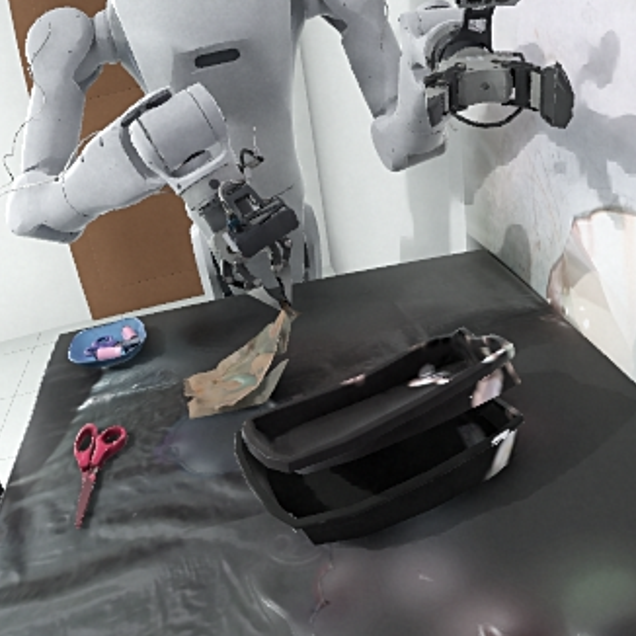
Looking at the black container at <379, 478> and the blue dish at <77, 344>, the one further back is the blue dish.
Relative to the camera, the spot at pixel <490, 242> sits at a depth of 102.7 centimeters.
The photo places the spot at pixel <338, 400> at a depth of 61.8 centimeters.
